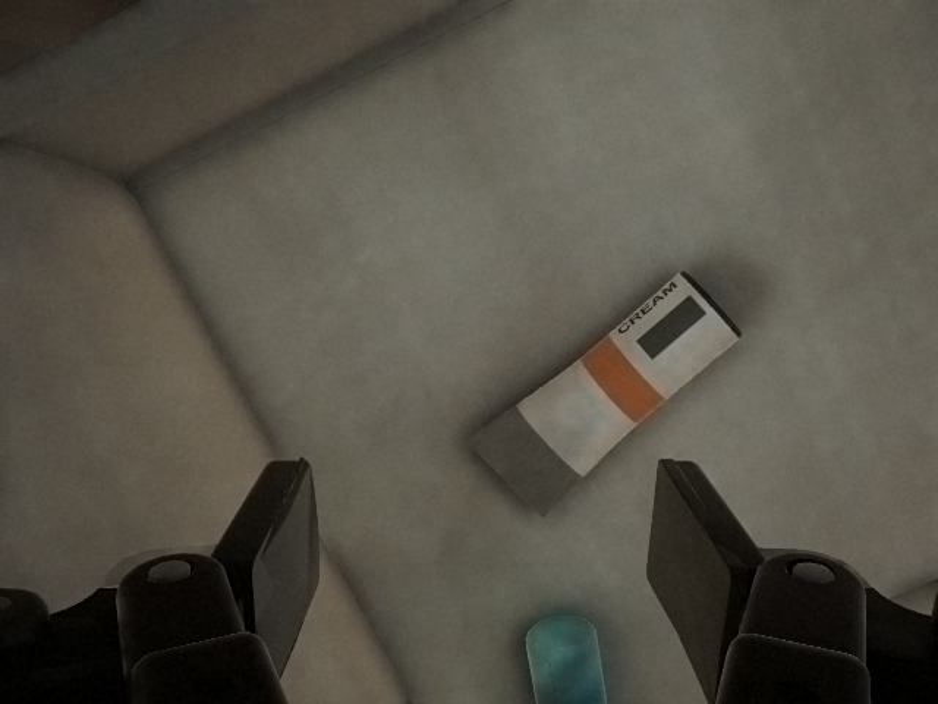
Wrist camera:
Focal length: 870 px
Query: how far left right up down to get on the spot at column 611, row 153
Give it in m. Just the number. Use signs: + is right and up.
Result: 0.047, 0.057
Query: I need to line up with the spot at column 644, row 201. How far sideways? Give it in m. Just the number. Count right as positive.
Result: 0.059
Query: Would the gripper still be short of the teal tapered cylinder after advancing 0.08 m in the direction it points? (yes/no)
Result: Yes
